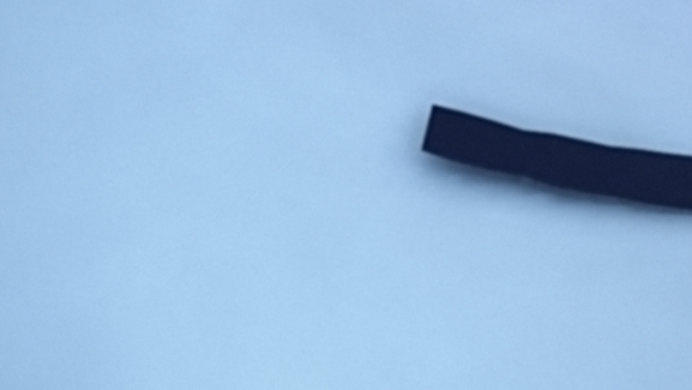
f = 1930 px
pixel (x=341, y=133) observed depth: 273 millimetres
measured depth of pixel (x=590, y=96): 288 millimetres
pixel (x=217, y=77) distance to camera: 278 millimetres
